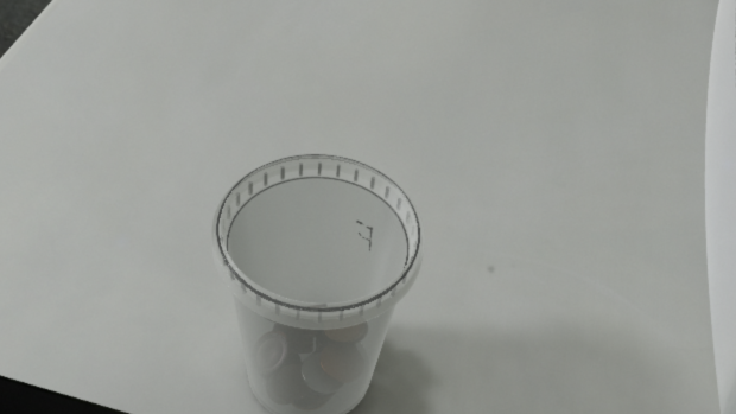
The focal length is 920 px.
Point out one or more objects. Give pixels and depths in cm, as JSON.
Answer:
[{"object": "translucent plastic cup", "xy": [335, 281], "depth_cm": 54.5}]

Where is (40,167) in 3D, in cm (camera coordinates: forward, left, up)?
(63.9, 22.5, 2.7)

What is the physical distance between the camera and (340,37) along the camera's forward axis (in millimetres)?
762

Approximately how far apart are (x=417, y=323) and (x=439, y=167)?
0.459ft

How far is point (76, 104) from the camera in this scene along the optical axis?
0.68 meters

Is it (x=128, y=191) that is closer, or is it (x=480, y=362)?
(x=480, y=362)

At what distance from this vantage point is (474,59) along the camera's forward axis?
75.8cm

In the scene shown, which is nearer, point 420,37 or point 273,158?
point 273,158

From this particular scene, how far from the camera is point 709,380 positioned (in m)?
0.57

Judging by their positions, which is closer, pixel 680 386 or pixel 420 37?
pixel 680 386

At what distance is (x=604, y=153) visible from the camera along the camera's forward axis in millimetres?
698

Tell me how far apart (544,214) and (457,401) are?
17.0 cm

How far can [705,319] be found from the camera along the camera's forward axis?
601 mm

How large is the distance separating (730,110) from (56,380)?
1.363ft

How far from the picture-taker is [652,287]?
24.20 inches

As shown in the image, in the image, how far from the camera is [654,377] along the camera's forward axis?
0.57m

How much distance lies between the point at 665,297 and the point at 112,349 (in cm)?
35.8

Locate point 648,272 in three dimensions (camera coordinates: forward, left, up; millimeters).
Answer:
(623, -192, -45)
